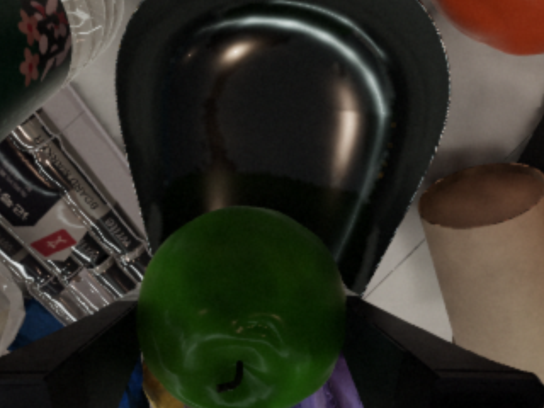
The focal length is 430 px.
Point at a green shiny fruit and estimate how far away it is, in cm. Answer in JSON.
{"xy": [225, 274], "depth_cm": 14.0}
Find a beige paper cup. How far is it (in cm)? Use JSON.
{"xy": [498, 218], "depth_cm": 18.2}
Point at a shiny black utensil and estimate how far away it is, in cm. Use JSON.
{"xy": [247, 85], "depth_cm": 19.9}
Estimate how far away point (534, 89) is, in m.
0.193
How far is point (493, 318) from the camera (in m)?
0.191
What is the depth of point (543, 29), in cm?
11.8
